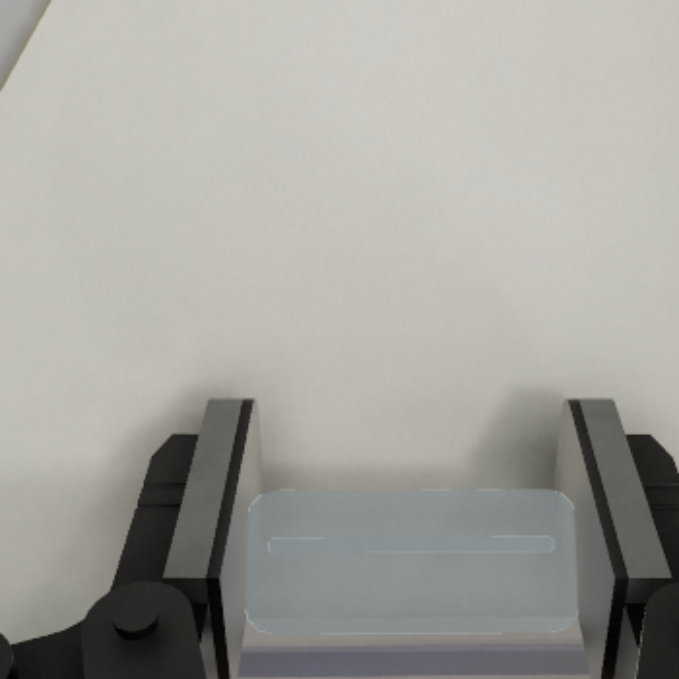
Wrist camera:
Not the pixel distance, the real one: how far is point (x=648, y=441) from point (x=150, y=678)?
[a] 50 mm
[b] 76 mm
[b] 76 mm
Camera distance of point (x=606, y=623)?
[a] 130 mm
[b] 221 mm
[a] 130 mm
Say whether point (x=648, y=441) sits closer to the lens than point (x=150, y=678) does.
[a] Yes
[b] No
[b] No
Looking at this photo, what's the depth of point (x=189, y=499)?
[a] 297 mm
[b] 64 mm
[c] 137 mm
[c] 137 mm
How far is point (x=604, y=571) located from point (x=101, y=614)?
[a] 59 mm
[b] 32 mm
[a] 59 mm
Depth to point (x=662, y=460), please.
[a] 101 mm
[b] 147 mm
[b] 147 mm
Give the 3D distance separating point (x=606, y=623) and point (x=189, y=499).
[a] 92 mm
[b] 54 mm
[b] 54 mm
